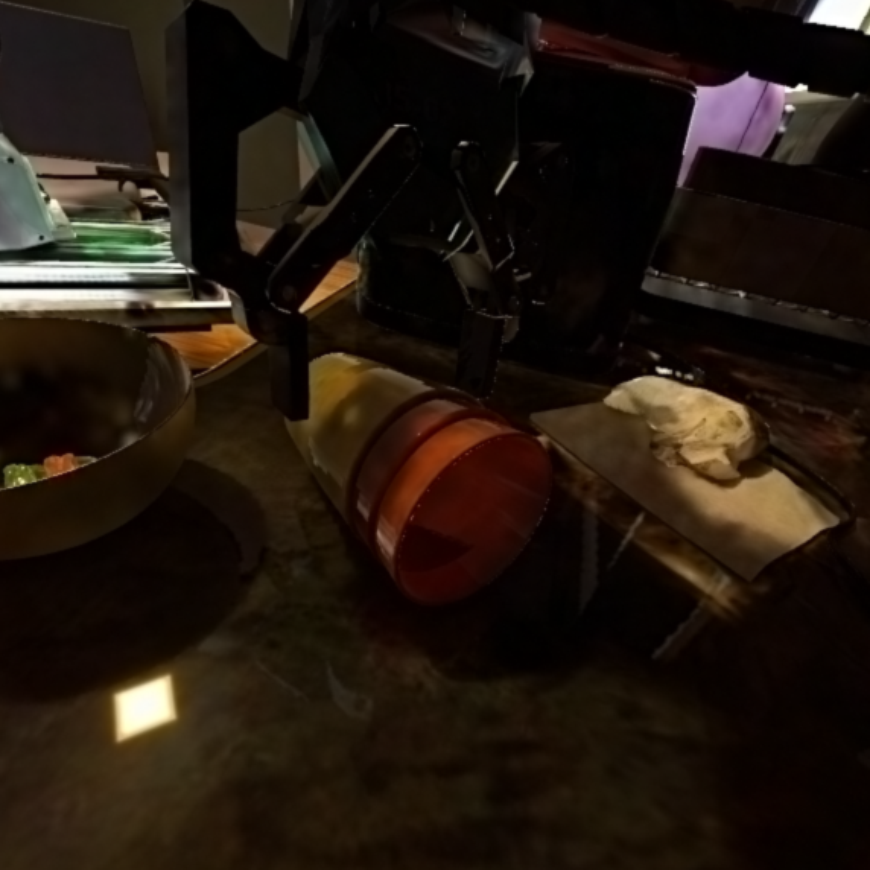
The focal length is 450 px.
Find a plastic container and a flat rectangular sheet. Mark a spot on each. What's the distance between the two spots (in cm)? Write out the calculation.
Plastic container: at (463, 498), depth ≈ 21.6 cm
Flat rectangular sheet: at (615, 449), depth ≈ 30.1 cm
Offset in the image plane ≈ 10.9 cm
Depth offset = 30.1 - 21.6 = 8.5 cm
Distance = √(offset in the image plane² + depth offset²) = √(10.9² + 8.5²) = 13.8 cm
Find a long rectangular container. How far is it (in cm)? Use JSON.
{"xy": [847, 203], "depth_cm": 39.3}
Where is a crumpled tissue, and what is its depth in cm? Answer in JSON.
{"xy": [736, 434], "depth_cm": 28.8}
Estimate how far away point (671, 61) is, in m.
0.275
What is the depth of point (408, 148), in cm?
13.8
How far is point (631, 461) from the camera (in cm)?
29.2
